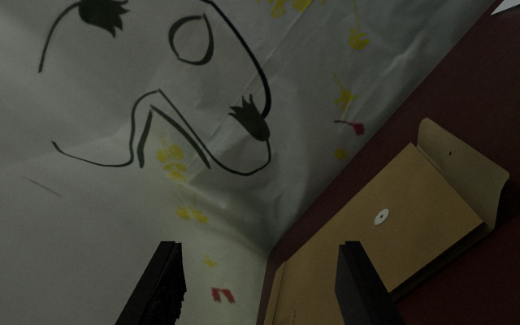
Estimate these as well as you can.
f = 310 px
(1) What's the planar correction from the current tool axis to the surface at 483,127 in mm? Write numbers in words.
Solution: Two hundred fifty-six millimetres to the right / nine millimetres up.
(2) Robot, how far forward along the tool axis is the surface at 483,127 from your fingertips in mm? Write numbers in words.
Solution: Two hundred twenty-nine millimetres.
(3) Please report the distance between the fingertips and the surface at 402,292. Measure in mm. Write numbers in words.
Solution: Two hundred six millimetres.
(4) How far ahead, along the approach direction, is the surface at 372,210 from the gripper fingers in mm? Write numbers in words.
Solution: Two hundred fifty-five millimetres.
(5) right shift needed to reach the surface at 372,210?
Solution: Yes.
